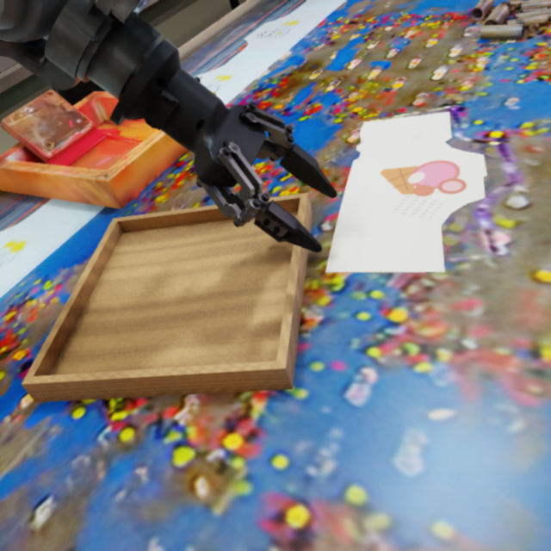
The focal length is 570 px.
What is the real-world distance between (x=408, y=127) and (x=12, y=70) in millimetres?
1072

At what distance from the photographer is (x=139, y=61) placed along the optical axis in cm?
42.6

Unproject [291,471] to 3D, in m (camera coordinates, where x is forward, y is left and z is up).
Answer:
(0.393, -0.011, -0.134)

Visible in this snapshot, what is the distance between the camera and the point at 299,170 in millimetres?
524

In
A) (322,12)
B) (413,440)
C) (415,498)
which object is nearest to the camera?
(415,498)

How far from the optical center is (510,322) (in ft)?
1.468

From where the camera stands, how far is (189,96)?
441 millimetres

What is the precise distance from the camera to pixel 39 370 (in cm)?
49.7

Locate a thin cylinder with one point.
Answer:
(543,20)

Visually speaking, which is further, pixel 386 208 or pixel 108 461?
pixel 386 208

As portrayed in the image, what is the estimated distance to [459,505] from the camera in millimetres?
350

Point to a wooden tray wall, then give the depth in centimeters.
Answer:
[228,375], 44.5 centimeters

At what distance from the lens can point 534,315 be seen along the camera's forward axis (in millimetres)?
447

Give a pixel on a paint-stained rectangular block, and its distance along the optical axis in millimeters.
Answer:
(70,138), 869 millimeters

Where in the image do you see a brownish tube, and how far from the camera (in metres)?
[502,10], 0.883 metres

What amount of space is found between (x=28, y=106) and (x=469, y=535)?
0.828 meters

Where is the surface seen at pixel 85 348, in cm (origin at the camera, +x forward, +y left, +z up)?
(52.7, 17.5, -6.7)

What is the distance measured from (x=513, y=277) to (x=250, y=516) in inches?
11.35

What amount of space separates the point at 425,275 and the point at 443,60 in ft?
1.564

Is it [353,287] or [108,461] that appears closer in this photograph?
[108,461]

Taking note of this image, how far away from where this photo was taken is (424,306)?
48.2cm
